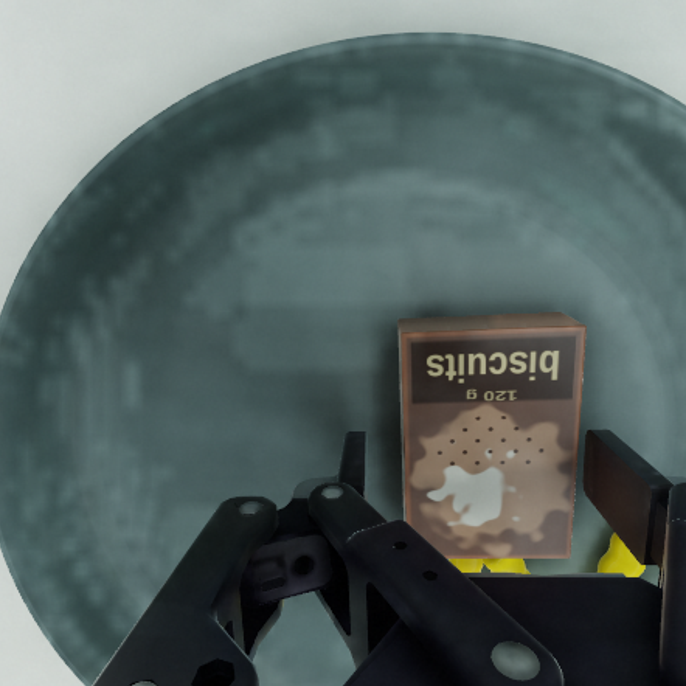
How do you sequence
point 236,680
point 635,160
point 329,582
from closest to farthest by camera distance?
1. point 236,680
2. point 329,582
3. point 635,160

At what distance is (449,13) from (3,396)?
0.17m

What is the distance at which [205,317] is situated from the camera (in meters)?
0.17

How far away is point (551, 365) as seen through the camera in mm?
143

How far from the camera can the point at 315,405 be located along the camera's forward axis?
0.17 metres

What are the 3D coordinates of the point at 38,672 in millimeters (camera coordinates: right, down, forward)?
(-134, 145, 217)

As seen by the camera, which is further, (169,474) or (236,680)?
(169,474)

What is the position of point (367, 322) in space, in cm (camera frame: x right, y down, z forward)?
(0.8, -0.7, 16.4)

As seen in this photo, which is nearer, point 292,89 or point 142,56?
point 292,89

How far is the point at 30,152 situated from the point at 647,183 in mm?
188

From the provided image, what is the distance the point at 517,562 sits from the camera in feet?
0.55

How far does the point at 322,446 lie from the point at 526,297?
85 mm

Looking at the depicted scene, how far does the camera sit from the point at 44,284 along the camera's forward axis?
0.14 metres

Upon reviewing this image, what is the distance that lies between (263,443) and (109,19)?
14.2 centimetres

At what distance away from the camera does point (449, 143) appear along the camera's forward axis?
0.14 m

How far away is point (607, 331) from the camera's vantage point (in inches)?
6.31

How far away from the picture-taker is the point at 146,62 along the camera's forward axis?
154 millimetres
